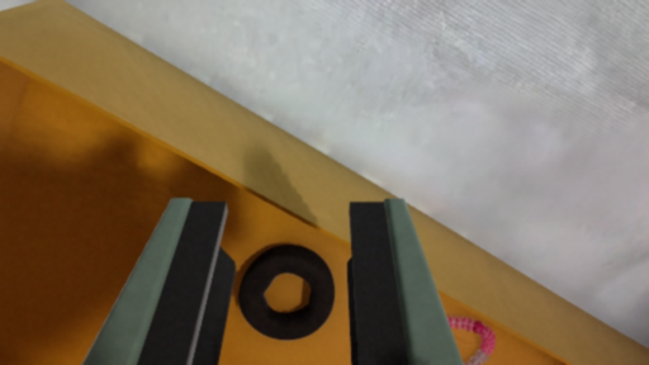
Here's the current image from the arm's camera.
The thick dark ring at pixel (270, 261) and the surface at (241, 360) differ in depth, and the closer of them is the thick dark ring at pixel (270, 261).
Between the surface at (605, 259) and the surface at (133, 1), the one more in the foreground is the surface at (133, 1).
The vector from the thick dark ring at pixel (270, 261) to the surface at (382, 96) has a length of 8 cm.
